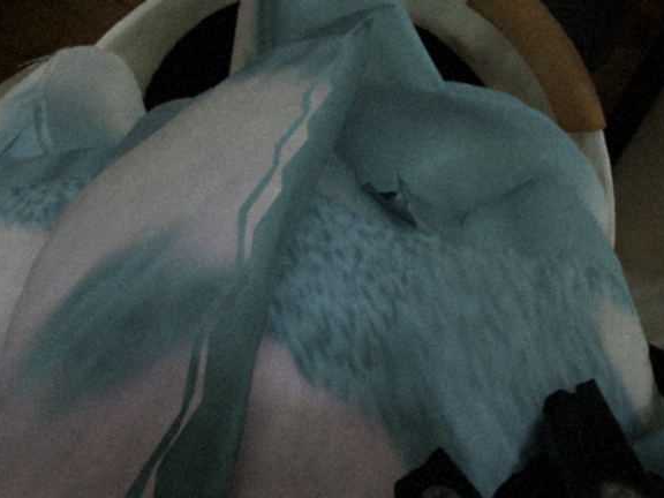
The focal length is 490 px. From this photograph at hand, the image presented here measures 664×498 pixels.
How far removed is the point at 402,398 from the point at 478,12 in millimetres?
331

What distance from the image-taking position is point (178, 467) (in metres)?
0.048

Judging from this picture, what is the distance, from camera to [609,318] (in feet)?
0.341

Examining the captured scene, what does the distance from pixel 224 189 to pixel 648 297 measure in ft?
2.529

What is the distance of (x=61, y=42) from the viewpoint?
3.289ft

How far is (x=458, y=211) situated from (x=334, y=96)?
39 mm

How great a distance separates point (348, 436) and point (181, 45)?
1.265ft

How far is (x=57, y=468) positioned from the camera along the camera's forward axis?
5.0cm

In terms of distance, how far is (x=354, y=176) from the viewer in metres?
0.108

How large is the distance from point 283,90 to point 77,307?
0.150 feet

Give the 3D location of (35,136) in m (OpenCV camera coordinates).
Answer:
(-0.103, -0.039, 0.167)

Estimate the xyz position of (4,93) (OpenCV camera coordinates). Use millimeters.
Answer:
(-129, -61, 189)

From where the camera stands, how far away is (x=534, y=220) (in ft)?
0.358

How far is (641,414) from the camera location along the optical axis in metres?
0.105

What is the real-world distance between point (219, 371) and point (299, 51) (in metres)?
0.060

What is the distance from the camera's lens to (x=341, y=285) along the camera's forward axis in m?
0.090

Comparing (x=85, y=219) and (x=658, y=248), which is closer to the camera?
(x=85, y=219)

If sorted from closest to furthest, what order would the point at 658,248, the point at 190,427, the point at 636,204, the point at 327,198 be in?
the point at 190,427 < the point at 327,198 < the point at 658,248 < the point at 636,204

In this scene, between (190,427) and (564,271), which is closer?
(190,427)

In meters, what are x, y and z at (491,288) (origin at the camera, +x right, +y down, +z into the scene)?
(0.032, 0.008, 0.100)

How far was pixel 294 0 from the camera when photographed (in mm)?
165

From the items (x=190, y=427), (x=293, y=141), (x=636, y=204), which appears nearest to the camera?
(x=190, y=427)

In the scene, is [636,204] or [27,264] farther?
[636,204]
